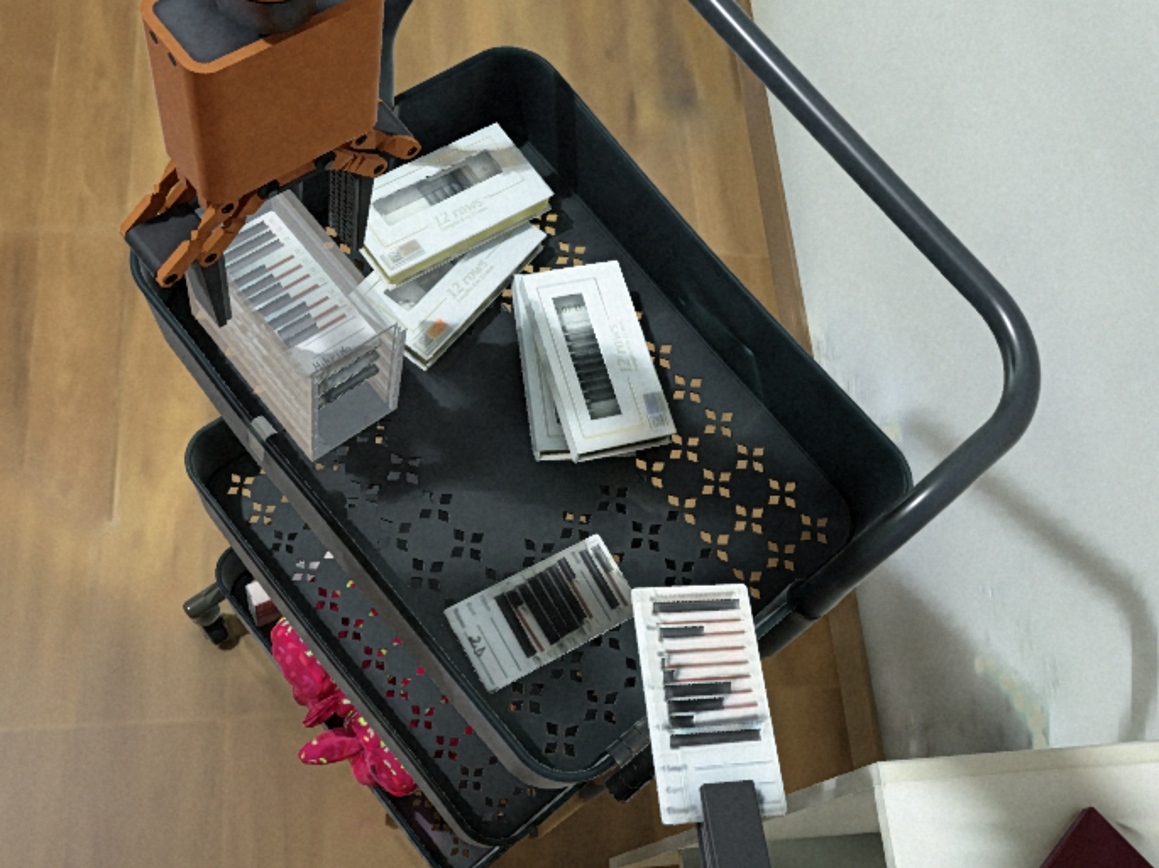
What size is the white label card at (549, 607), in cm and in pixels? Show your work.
Real size ≈ 9.8 cm
Edge pixels: (465, 653), (619, 570)
Apparent size = √((619 - 465)² + (653 - 570)²) = 175 px
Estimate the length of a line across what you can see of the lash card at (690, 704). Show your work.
Real size ≈ 5.2 cm
Edge pixels: (646, 710), (766, 694)
Apparent size = √((766 - 646)² + (710 - 694)²) = 121 px
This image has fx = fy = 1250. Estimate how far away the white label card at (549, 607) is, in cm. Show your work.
Distance = focal length · real size / apparent size = 1250 · 9.8 / 175 = 70.0 cm
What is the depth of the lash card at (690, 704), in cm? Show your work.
Distance = focal length · real size / apparent size = 1250 · 5.2 / 121 = 53.7 cm
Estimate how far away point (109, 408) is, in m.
1.352
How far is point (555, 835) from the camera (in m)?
1.277
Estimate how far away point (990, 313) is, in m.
0.621
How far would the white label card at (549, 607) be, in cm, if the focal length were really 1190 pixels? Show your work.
Distance = focal length · real size / apparent size = 1190 · 9.8 / 175 = 66.6 cm
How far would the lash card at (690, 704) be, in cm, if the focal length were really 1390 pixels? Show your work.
Distance = focal length · real size / apparent size = 1390 · 5.2 / 121 = 59.7 cm
